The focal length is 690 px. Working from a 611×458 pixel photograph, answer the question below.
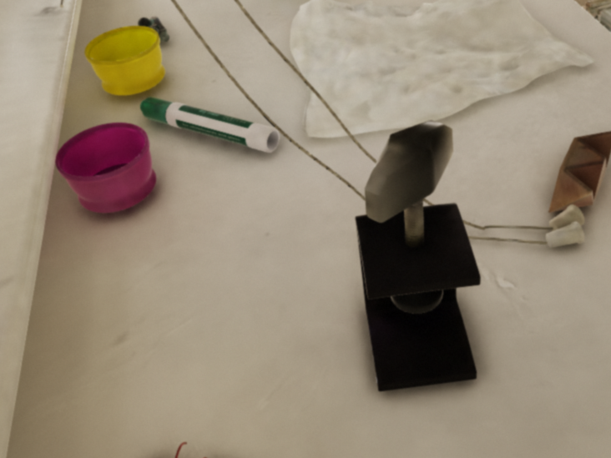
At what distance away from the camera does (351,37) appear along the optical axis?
0.554 metres

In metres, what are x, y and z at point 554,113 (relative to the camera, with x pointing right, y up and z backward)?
(0.173, 0.080, -0.471)

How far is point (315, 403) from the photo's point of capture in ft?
1.077

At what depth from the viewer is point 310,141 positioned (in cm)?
48.6

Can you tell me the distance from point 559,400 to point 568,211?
0.119m

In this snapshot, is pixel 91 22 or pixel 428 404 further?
pixel 91 22

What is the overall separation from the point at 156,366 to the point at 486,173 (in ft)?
0.762

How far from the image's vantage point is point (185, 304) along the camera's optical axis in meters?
0.388

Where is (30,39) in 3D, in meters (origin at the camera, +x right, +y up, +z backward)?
(-0.193, 0.133, -0.492)

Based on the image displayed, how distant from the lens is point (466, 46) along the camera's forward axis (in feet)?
1.766

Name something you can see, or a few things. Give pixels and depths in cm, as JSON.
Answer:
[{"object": "black clamp", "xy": [406, 318], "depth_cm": 34.9}, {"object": "blind tassel", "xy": [563, 236], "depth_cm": 37.4}, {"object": "green marker", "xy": [204, 124], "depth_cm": 49.3}, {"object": "white crumpled paper", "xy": [465, 36], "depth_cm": 54.2}, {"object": "purple cup", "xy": [113, 159], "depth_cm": 47.9}, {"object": "yellow cup", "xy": [133, 73], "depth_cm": 54.4}]

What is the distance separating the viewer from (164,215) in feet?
1.468

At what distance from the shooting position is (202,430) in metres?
0.327

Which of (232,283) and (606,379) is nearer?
(606,379)

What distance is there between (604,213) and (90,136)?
1.085 ft

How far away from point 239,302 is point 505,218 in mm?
163

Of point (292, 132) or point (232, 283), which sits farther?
point (292, 132)

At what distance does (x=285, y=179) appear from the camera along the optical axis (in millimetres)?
458
